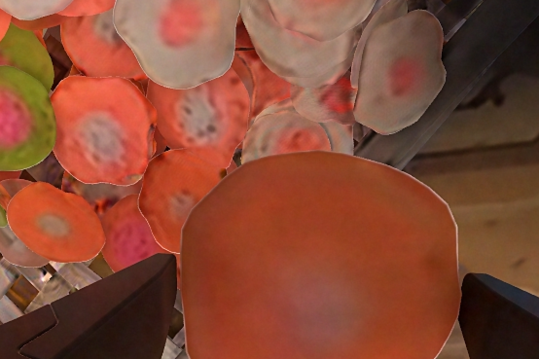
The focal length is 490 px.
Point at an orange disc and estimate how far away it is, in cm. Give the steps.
Position in the image: (71, 224)
Edges: (22, 189), (91, 258)
Size in the image = √((91 − 22)² + (258 − 189)²) = 98 px
Real size ≈ 6.6 cm
Distance from the camera = focal length × real size ÷ size in the image = 490 × 6.6 ÷ 98 = 33.0 cm
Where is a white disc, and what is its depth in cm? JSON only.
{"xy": [197, 37], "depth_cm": 26.7}
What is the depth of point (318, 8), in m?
0.256
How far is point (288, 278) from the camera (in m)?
0.104
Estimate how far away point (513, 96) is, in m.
0.314
